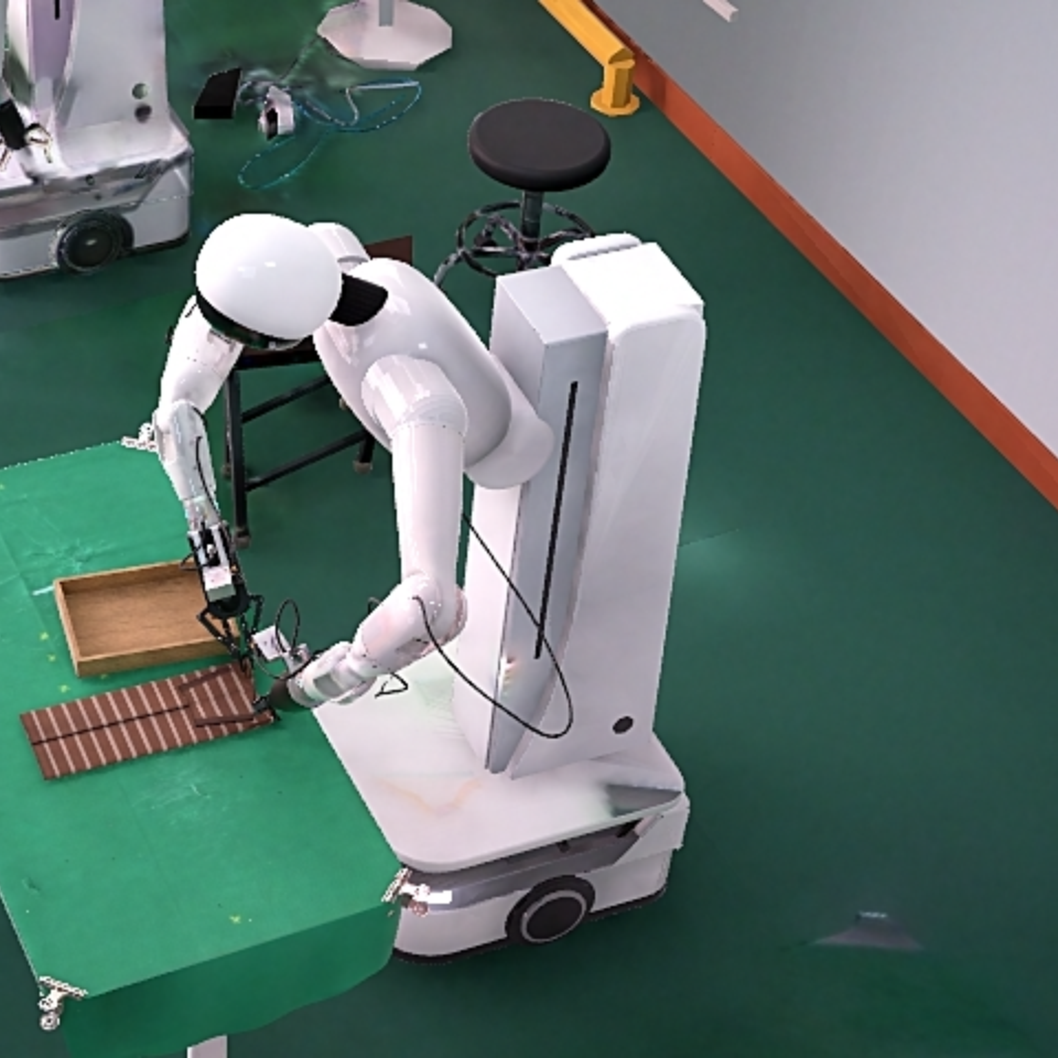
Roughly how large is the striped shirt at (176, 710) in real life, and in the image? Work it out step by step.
True span ≈ 38.4 cm
Opposite edges: (33, 749), (255, 689)
Span in pixels = √((255 − 33)² + (749 − 689)²) = 230 px
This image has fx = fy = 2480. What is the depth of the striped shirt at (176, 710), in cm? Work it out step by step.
Depth = focal length × true span ÷ span in pixels = 2480 × 38.4 ÷ 230 = 414.1 cm
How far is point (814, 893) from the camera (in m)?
4.778
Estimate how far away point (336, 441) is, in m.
5.535
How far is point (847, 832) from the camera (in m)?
4.901
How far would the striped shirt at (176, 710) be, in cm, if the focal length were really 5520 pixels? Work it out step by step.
Depth = focal length × true span ÷ span in pixels = 5520 × 38.4 ÷ 230 = 921.6 cm
